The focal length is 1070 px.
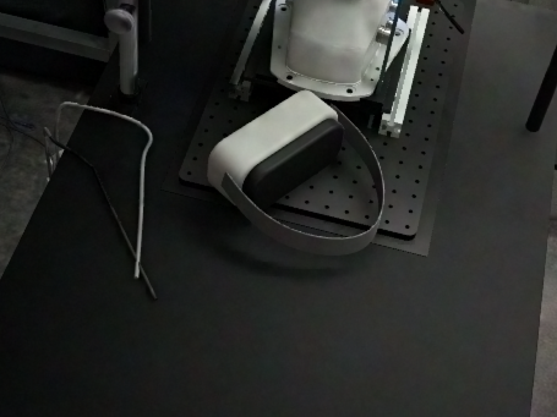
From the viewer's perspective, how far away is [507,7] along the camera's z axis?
161.7 cm

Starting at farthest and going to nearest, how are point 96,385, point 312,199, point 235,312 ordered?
point 312,199 → point 235,312 → point 96,385

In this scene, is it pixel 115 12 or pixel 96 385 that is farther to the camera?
pixel 115 12

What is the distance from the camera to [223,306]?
48.88 inches

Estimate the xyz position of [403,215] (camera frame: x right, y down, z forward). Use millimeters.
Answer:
(155, 9, 1333)

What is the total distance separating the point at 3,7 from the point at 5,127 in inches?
11.97

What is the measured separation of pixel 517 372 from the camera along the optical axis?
122.1 cm

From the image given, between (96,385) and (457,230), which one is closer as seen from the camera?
(96,385)

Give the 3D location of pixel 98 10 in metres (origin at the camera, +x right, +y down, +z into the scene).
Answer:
(-0.443, -0.488, 2.635)

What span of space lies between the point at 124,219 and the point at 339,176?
27.7cm

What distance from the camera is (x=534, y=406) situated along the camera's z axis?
236.3cm

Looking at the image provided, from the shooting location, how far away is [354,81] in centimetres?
139.3

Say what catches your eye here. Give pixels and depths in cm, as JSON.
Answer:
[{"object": "headset", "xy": [254, 160], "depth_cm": 126.6}]

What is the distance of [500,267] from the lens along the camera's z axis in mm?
1312

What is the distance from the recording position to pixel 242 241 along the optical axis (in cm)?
130.2

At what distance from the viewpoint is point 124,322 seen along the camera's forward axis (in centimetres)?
121.7

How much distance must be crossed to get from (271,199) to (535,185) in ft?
1.162

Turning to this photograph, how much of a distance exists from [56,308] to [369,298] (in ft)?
1.189
